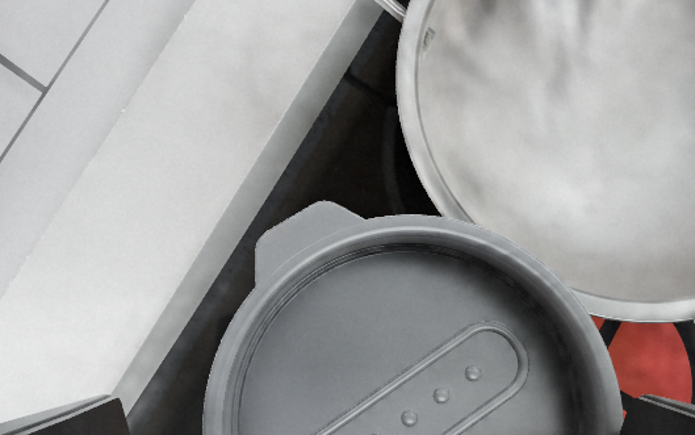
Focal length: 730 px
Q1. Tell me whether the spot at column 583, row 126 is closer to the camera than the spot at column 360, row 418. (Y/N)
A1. N

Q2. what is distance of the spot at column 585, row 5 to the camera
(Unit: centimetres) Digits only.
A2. 17.6

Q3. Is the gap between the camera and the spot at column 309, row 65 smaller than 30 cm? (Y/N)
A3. Y

